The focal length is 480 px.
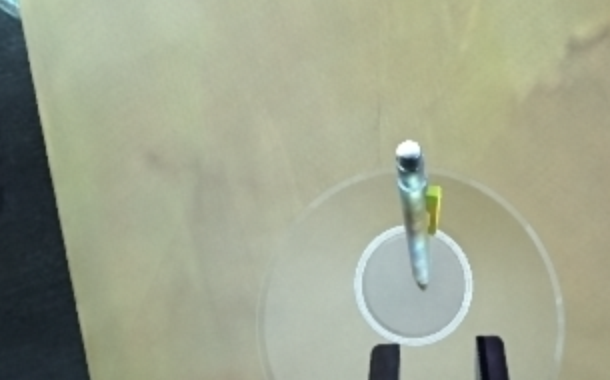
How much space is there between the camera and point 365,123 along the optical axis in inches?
10.46

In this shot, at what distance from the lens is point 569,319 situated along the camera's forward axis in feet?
0.751

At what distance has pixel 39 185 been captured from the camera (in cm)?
112.1

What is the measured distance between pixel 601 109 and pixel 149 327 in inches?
10.65

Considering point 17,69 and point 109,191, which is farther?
point 17,69

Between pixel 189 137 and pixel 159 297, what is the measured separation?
8.7 cm

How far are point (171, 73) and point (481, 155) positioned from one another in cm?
18.3

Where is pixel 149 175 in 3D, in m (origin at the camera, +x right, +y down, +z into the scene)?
(-0.080, -0.010, 0.291)

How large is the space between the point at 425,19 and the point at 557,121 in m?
0.096

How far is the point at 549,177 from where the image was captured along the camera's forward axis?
23.8cm

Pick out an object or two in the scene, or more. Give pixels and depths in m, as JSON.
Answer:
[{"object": "pen", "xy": [413, 183], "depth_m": 0.128}]

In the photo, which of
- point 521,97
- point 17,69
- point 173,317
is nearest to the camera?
point 521,97

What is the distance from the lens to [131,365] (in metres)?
0.282

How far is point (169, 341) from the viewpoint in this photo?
10.96 inches

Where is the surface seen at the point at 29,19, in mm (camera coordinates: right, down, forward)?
(-154, -103, 320)

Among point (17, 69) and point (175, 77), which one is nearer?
point (175, 77)

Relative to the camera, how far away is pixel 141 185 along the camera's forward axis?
292 mm

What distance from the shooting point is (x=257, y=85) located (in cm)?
28.3
